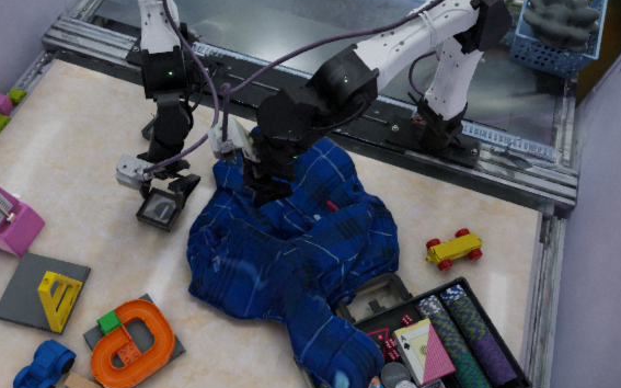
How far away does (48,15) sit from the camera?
125.8 cm

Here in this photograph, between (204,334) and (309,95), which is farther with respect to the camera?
(204,334)

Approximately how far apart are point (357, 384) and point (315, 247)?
0.233 m

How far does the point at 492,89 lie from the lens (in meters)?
1.317

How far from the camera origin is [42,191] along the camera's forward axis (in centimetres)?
106.6

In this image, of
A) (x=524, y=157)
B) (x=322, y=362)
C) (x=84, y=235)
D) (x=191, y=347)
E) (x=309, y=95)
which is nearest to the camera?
(x=309, y=95)

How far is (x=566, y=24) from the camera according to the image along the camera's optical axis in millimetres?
1261

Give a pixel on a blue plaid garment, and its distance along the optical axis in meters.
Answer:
[342, 236], 0.980 meters

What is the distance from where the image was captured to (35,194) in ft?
3.482

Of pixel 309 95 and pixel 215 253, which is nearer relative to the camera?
pixel 309 95

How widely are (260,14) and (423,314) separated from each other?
0.842 metres

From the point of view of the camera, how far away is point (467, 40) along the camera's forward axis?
0.870 meters

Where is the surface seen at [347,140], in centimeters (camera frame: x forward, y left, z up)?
(120.3, -8.0, 11.5)

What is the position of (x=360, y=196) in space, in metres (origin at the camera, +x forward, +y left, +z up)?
(1.060, -0.095, -0.005)

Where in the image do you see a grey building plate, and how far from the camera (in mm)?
(30, 312), 927 mm

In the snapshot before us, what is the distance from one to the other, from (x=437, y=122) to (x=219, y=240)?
0.473 meters

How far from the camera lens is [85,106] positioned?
1.182 meters

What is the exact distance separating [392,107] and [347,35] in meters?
0.486

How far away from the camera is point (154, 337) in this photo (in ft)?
2.996
